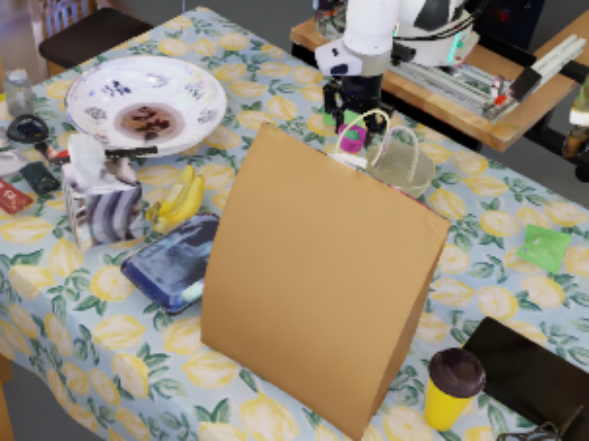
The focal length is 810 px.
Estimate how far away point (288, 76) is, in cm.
194.9
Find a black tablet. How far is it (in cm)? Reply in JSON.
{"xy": [545, 377], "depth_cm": 132.7}
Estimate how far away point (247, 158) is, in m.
1.19
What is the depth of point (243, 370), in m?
1.31
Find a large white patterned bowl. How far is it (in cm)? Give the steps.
Location: (98, 107)
Endpoints: (64, 105), (227, 105)
Size in pixels = 227 − 64 = 163 px
Real size ≈ 33.8 cm
Depth = focal length × real size / size in pixels = 810 × 33.8 / 163 = 168.0 cm
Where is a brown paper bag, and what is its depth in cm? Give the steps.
Location: (296, 216)
Endpoints: (217, 227), (425, 296)
Size in pixels = √((425 − 217)² + (296 − 227)²) = 219 px
Real size ≈ 31.8 cm
Depth = focal length × real size / size in pixels = 810 × 31.8 / 219 = 117.6 cm
